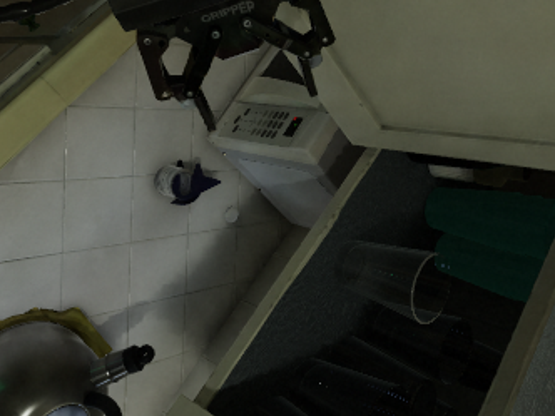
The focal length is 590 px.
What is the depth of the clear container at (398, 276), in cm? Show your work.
Real span ≈ 15.0 cm
Opposite edges: (341, 245), (447, 297)
Span in the image = √((447 - 341)² + (297 - 245)²) = 118 px
Depth = focal length × real span / span in the image = 590 × 15.0 / 118 = 75.0 cm
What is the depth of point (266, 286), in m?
1.149
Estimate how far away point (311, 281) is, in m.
0.756
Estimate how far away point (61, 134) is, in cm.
86.0
